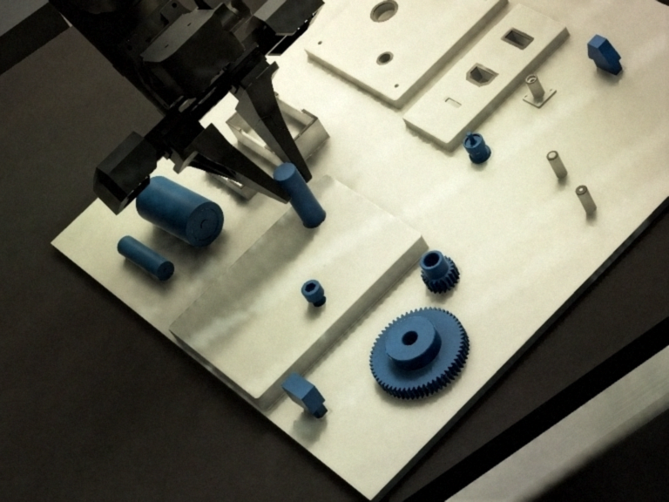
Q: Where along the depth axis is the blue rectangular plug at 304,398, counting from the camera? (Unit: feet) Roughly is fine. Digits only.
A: 4
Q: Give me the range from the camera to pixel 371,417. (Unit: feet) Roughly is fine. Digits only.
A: 4
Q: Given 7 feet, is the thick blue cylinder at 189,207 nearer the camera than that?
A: yes
